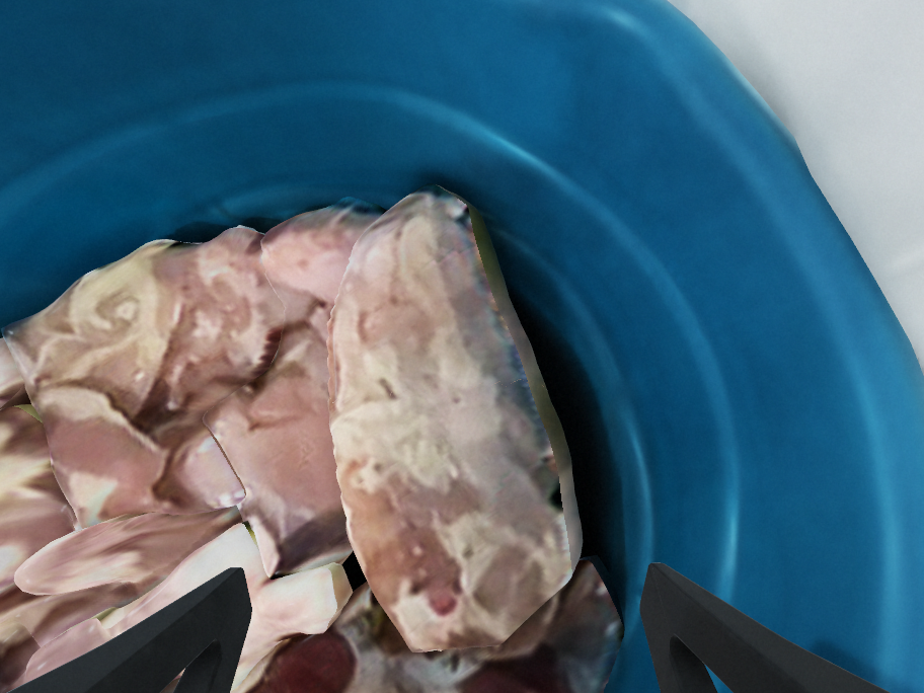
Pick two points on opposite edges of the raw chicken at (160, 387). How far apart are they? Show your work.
Physical size ≈ 12.4 cm
Edge pixels: (126, 256), (194, 513)
Size in pixels = √((194 − 126)² + (513 − 256)²) = 266 px
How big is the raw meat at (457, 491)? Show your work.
Physical size ≈ 10.7 cm
Edge pixels: (443, 389), (479, 647)
Size in pixels = √((479 − 443)² + (647 − 389)²) = 260 px
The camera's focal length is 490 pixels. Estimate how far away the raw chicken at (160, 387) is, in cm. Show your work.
Depth = focal length × physical size / size in pixels = 490 × 12.4 / 266 = 22.8 cm
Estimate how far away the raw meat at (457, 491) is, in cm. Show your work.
Depth = focal length × physical size / size in pixels = 490 × 10.7 / 260 = 20.2 cm
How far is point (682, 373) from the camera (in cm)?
20.4
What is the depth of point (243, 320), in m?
0.23
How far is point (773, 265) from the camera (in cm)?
15.6
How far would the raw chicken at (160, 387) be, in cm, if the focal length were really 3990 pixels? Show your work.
Depth = focal length × physical size / size in pixels = 3990 × 12.4 / 266 = 186.0 cm
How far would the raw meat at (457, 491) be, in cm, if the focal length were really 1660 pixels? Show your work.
Depth = focal length × physical size / size in pixels = 1660 × 10.7 / 260 = 68.3 cm
